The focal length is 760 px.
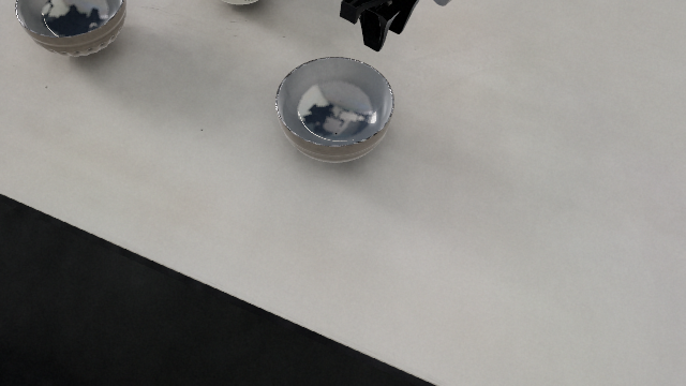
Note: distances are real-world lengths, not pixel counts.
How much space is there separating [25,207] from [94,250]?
0.85 m

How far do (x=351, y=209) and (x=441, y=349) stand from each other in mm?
197

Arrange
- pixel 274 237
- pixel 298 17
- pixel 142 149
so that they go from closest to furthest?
pixel 274 237, pixel 142 149, pixel 298 17

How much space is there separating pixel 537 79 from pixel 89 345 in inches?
42.74

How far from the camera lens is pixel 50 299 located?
1653mm

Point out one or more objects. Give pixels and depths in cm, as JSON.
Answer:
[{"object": "steel bowl", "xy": [360, 110], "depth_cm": 95.5}]

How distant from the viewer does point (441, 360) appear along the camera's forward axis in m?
0.79

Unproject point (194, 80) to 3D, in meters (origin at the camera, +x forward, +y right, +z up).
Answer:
(1.008, -0.196, 0.148)

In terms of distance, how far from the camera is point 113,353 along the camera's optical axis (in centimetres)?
158.5

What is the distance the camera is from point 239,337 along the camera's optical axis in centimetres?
160.8

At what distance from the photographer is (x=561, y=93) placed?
1.00 m

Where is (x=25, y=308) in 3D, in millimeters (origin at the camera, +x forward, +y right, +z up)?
(1641, -684, -248)

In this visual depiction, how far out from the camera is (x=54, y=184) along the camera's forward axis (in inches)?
35.90

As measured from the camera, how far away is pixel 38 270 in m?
1.69

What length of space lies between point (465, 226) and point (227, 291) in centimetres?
28.1

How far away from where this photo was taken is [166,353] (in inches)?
62.44

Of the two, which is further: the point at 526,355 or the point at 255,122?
the point at 255,122

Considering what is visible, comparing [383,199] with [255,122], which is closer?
[383,199]
